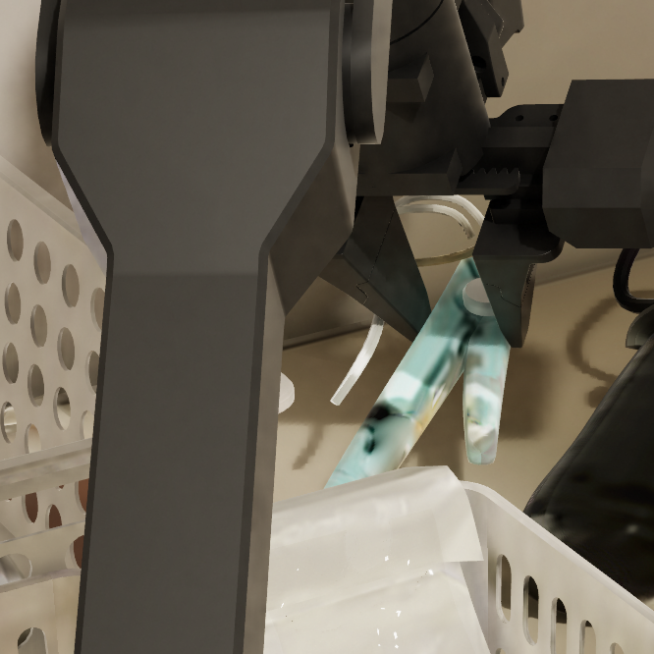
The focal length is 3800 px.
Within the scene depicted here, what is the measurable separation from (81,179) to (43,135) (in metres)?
0.034

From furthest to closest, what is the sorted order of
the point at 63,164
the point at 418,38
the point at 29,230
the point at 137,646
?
1. the point at 29,230
2. the point at 418,38
3. the point at 63,164
4. the point at 137,646

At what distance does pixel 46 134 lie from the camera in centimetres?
93.8

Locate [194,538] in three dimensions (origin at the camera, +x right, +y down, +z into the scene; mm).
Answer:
(-30, 48, 867)

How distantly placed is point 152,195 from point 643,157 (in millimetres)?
353

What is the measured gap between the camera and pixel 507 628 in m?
1.159

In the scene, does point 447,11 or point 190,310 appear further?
point 447,11

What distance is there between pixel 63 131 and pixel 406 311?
0.418m

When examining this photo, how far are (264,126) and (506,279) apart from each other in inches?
14.75

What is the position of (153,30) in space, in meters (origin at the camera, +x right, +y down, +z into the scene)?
(-0.042, -0.071, 0.918)

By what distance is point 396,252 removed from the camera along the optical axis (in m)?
1.315

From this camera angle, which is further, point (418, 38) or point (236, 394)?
point (418, 38)

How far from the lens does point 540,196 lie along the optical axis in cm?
126.1

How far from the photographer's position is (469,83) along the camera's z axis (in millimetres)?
1246

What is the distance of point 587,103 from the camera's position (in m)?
1.253

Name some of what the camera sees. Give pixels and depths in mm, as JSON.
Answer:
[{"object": "translucent plastic sheet", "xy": [303, 613], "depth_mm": 1135}, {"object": "teal strip", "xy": [450, 344], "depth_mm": 1315}]

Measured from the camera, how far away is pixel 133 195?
0.906 meters

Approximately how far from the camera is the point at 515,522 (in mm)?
1142
